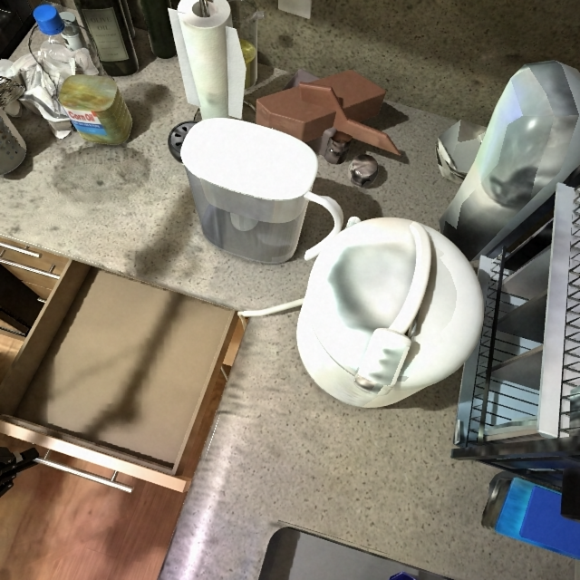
Is the camera more than 60 cm away from the corn oil at column 83, row 82? Return a boolean. True
Tell me the distance from the viewpoint to the white oval lid at column 274, row 168. Maybe 68.7 cm.
I'm checking: the blue bottle cap at column 46, row 14 further than 30 cm from the camera? Return a boolean. True
please estimate depth for the water filter pitcher at column 236, row 220 Approximately 76.2 cm.
Check whether the distance from the camera to the white rice cooker at column 403, row 274 is below 39 cm. Return a boolean. False
the depth at the spot at column 144, row 333? Depth: 96.5 cm.
What depth does the camera see the spot at column 486, row 173 at? About 72.4 cm.
Let me know the depth of the spot at column 482, row 229. Roughly 81.6 cm from the viewpoint.
